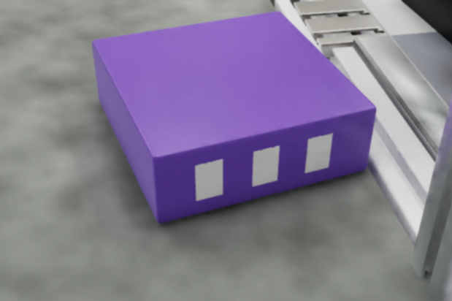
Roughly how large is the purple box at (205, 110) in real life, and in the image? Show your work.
True size ≈ 12.8 cm
Edges: (115, 134), (343, 75)
Size in the image = √((343 - 115)² + (134 - 75)²) = 236 px
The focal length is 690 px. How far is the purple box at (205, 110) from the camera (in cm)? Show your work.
Distance = focal length · true size / size in the image = 690 · 12.8 / 236 = 37.4 cm
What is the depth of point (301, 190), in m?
0.366
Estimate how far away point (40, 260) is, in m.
0.316
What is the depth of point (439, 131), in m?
0.405
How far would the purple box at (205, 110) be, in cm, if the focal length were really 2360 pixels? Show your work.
Distance = focal length · true size / size in the image = 2360 · 12.8 / 236 = 128.0 cm
